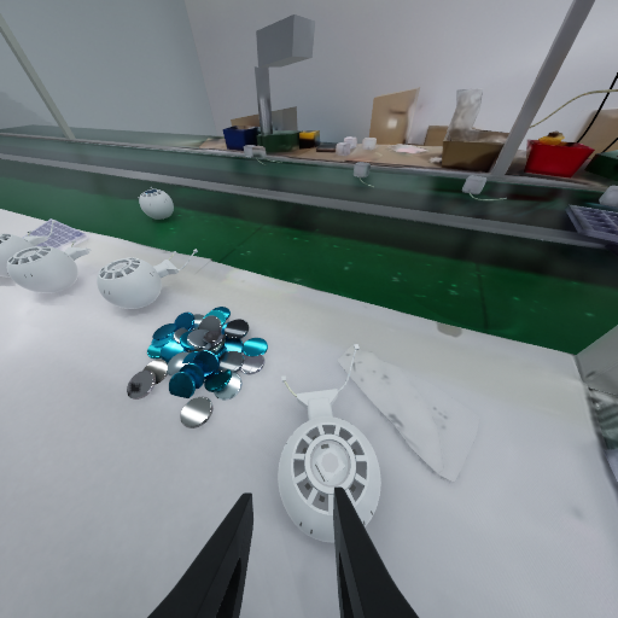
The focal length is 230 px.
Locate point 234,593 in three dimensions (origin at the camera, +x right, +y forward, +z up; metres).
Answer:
(-0.020, 0.063, -0.077)

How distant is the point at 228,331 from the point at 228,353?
0.085 ft

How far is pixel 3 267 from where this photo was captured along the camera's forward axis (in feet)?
1.100

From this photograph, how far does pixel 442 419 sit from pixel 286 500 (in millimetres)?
145

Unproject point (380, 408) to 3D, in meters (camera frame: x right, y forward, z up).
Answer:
(0.063, 0.205, -0.087)

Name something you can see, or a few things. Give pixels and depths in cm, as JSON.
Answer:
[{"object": "grey box-shaped machine", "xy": [281, 41], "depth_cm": 67.0}, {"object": "mirror disc", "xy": [250, 344], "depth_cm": 25.7}, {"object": "white sheet", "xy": [413, 415], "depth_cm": 20.2}, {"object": "red bin", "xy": [544, 153], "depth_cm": 63.9}, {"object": "brown bin", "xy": [461, 139], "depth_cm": 72.7}, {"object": "white housing", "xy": [60, 275], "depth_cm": 31.5}]

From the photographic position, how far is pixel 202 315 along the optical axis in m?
0.291

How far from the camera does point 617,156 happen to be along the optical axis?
23.85 inches

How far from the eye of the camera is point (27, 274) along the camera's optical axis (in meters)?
0.294

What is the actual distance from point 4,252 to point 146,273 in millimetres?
242

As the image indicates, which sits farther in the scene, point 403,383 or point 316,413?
point 403,383

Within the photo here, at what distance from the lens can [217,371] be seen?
234mm

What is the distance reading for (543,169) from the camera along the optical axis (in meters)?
0.658

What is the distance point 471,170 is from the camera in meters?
0.697

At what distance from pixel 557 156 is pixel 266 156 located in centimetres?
87.8

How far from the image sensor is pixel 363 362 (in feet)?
0.787

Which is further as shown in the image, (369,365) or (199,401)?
(369,365)
